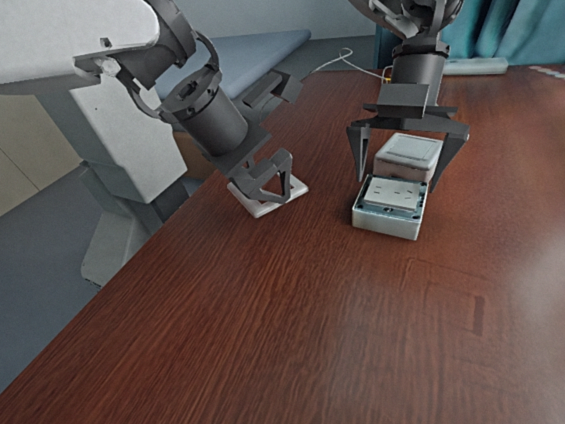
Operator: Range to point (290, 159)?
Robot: 29.9 cm
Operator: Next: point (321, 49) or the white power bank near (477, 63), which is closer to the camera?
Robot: the white power bank near (477, 63)
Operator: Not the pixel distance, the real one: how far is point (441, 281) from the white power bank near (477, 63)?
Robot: 70.3 cm
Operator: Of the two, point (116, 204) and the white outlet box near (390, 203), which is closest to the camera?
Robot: the white outlet box near (390, 203)
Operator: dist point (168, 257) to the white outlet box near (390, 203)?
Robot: 32.5 cm
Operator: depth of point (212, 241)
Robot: 42.1 cm
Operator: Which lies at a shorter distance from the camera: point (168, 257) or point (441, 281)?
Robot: point (441, 281)
